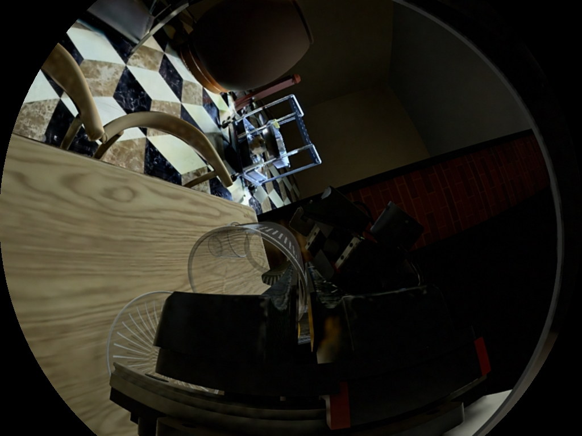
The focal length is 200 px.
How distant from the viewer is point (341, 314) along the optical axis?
33 millimetres

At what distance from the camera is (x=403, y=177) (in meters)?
1.196

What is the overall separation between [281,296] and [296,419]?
59 mm

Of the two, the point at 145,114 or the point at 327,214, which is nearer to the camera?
the point at 327,214

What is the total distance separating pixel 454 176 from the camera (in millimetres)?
1071

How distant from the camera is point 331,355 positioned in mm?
46

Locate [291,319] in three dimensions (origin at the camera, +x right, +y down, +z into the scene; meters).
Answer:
(0.000, 0.043, 0.078)

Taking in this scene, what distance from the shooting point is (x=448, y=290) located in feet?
4.386

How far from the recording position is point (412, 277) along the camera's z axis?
11.17 inches

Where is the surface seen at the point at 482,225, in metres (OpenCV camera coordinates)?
(1.359, 0.050, 0.964)

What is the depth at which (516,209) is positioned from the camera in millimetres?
848

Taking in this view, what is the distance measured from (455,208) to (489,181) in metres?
0.417

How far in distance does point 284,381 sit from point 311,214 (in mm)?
171

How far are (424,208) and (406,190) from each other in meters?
0.174

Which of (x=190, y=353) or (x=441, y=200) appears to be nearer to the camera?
(x=190, y=353)

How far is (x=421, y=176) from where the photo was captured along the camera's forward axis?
45.44 inches

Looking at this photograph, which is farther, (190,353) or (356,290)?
(356,290)
